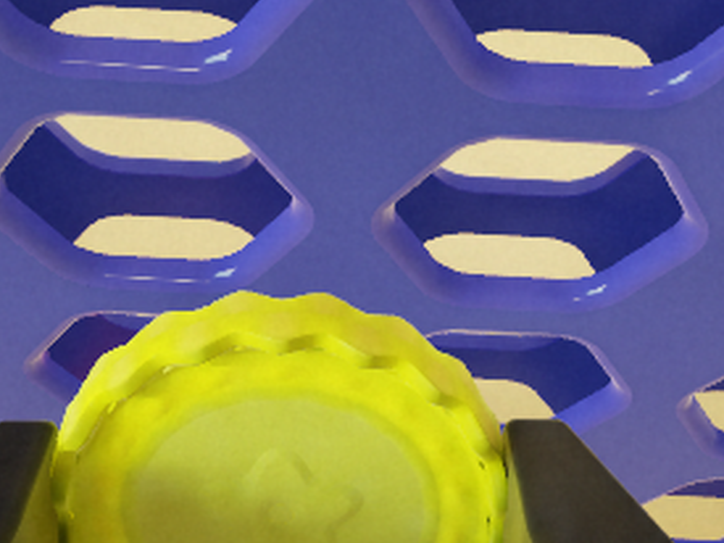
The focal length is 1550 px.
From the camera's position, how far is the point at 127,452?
103 mm

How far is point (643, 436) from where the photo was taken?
0.563 ft

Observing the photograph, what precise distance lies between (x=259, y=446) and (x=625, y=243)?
0.226 ft

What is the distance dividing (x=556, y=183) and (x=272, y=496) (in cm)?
6.1

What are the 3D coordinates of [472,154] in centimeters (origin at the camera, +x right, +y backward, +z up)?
(2.7, -37.8, 2.8)

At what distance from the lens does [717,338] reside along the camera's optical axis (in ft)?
0.500

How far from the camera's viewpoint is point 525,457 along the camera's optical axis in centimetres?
10.0

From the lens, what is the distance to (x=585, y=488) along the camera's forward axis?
0.096 metres

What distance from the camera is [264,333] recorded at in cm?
9.7

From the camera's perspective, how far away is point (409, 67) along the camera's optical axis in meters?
0.119

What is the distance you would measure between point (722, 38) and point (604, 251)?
0.047m

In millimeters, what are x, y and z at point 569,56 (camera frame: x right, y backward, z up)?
(53, -395, 54)

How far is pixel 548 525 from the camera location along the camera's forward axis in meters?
0.092
